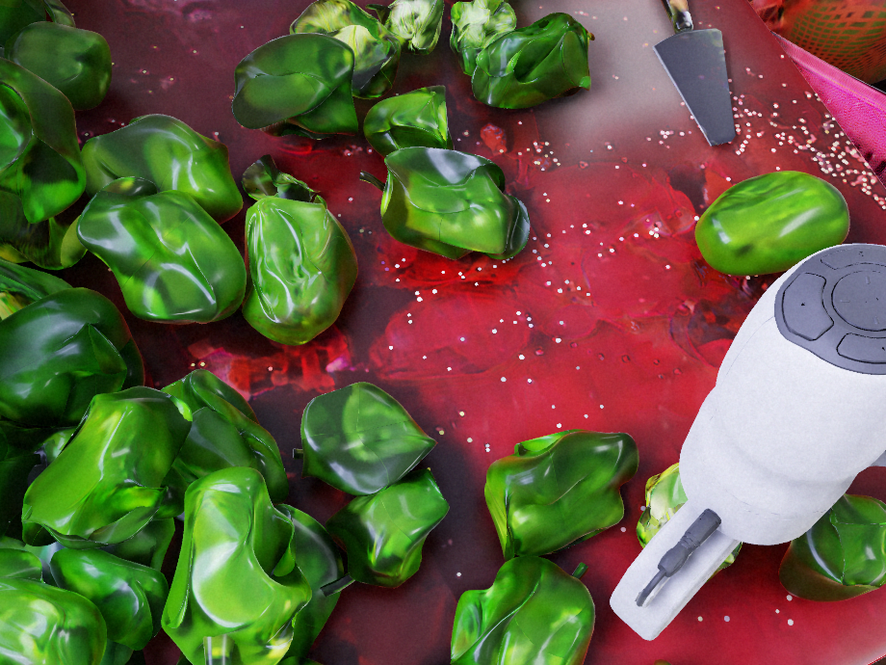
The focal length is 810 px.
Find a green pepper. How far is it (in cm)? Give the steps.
Position in the image: (503, 82)
Opposite edges: (470, 79), (588, 46)
Apparent size = √((588 − 470)² + (79 − 46)²) = 123 px
Physical size ≈ 11.1 cm
Distance = focal length × physical size / apparent size = 810 × 11.1 / 123 = 73.1 cm
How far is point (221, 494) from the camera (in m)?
0.437
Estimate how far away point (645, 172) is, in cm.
73.6
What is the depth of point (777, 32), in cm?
100.8
